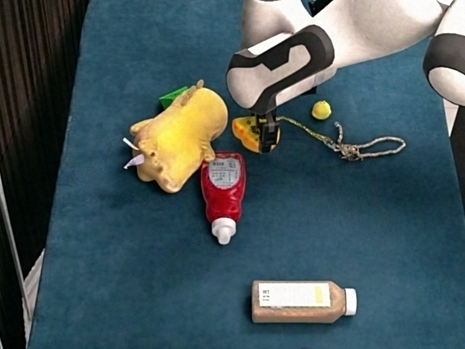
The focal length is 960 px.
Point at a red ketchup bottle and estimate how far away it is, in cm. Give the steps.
Position in the image: (231, 179)
Opposite edges: (201, 187), (244, 187)
Apparent size = 244 - 201 = 43 px
Actual size: about 7.3 cm
Depth = focal length * actual size / apparent size = 960 * 7.3 / 43 = 163.0 cm
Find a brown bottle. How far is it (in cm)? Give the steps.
Position in the image: (268, 306)
Opposite edges: (298, 322), (299, 281)
Apparent size = sqrt((299 - 298)^2 + (322 - 281)^2) = 41 px
Actual size: about 6.4 cm
Depth = focal length * actual size / apparent size = 960 * 6.4 / 41 = 149.9 cm
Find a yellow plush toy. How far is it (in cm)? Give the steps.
Position in the image: (185, 147)
Opposite edges: (137, 173), (221, 99)
Apparent size = sqrt((221 - 137)^2 + (173 - 99)^2) = 112 px
Actual size: about 19.8 cm
Depth = focal length * actual size / apparent size = 960 * 19.8 / 112 = 169.7 cm
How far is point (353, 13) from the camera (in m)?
1.223
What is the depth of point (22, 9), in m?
1.868
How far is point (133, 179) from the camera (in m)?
1.700
